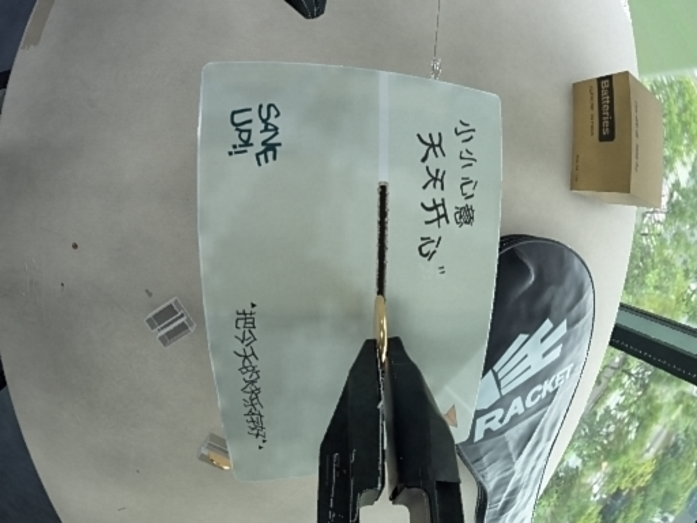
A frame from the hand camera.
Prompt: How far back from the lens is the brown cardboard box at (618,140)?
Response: 25.2 centimetres

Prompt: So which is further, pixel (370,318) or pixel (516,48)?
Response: Pixel (516,48)

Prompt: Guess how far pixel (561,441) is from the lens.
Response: 42.7 centimetres

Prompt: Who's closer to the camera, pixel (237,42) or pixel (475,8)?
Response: Pixel (237,42)

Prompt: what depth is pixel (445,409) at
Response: 14.7 centimetres

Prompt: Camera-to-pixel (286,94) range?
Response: 10.4 centimetres

